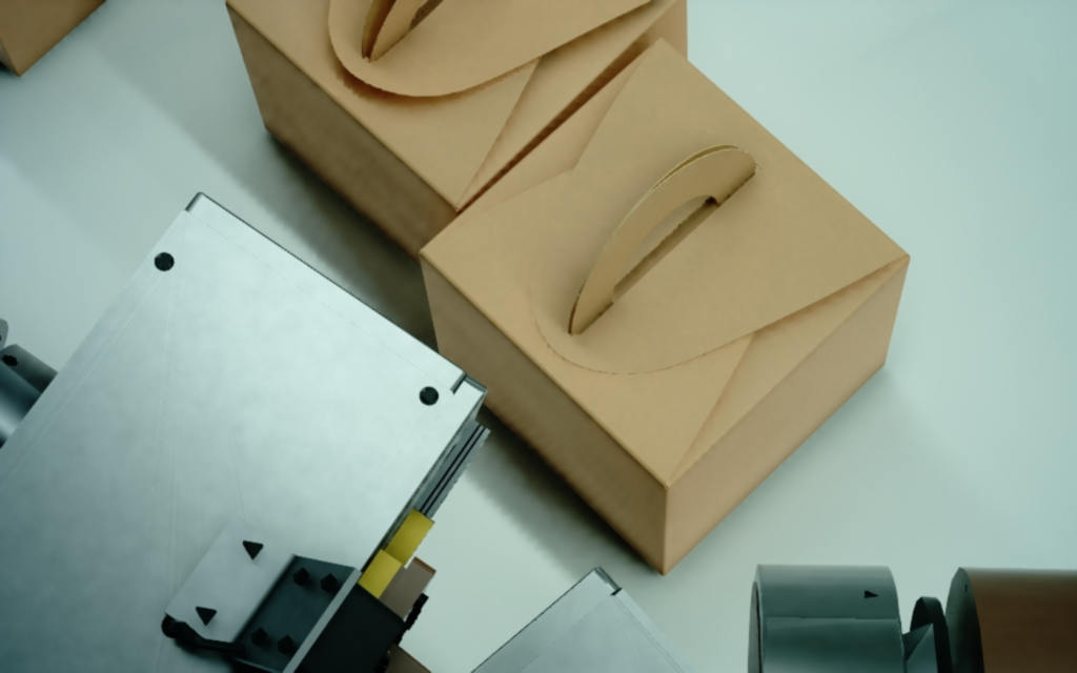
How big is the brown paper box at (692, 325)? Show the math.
Physical size ≈ 11.9 cm
Edge pixels: (528, 153), (804, 441)
Size in the image = √((804 − 528)² + (441 − 153)²) = 399 px
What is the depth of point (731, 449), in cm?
65.0
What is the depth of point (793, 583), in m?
0.288
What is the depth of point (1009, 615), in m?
0.281
